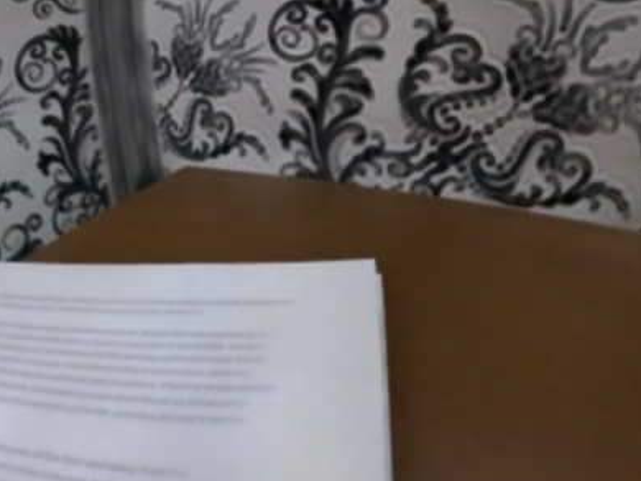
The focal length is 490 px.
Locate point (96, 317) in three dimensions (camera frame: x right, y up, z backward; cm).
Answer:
(-8.6, -2.8, -17.1)

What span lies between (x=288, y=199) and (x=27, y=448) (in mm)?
202

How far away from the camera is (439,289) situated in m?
0.194

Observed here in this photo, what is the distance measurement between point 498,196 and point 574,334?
0.414 ft

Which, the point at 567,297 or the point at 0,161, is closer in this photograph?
the point at 567,297

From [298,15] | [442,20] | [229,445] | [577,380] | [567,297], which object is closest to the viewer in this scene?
[229,445]

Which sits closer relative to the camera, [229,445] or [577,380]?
[229,445]

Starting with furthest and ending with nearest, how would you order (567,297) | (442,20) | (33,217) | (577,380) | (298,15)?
(33,217) → (298,15) → (442,20) → (567,297) → (577,380)

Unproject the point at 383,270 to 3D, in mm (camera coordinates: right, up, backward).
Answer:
(27, -13, -210)

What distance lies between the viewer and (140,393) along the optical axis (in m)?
0.136

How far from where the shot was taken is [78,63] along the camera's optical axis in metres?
0.322

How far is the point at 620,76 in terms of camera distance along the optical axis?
206 millimetres

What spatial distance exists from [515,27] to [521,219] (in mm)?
104

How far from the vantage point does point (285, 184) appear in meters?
0.308

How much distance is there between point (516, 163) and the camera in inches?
10.12

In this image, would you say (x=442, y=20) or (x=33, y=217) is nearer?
(x=442, y=20)

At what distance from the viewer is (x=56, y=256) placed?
0.236 metres

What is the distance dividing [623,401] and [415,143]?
192 mm

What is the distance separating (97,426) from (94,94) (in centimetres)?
29.9

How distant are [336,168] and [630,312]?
20.1 cm

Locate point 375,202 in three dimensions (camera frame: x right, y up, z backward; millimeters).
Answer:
(31, 22, -276)

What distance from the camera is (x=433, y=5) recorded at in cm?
23.7

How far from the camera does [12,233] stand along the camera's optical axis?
0.981 ft
